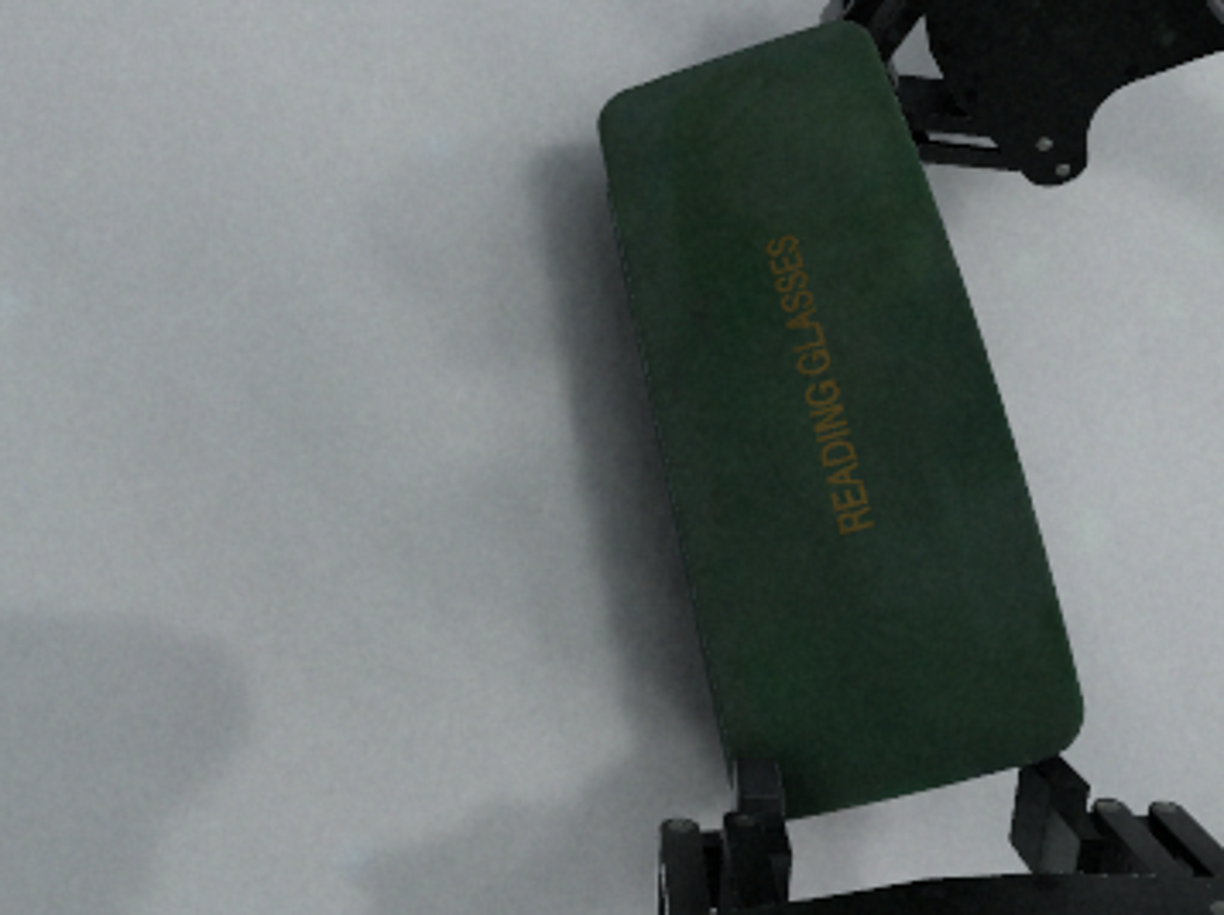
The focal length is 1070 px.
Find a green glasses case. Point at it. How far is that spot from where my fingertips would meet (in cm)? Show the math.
Where the fingertips would meet: pixel (899, 809), depth ≈ 18.2 cm
Green glasses case: pixel (858, 433), depth ≈ 19.8 cm
Forward = object depth − fingertip depth = 19.8 − 18.2 = 1.6 cm
Right of the fingertips ≈ -0.6 cm
Down from the fingertips ≈ -6.8 cm
Distance = √(forward² + right² + down²) = √(1.6² + (-0.6)² + (-6.8)²) = 7.0 cm
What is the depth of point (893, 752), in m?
0.18
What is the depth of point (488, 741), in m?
0.21
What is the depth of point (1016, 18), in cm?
23.6
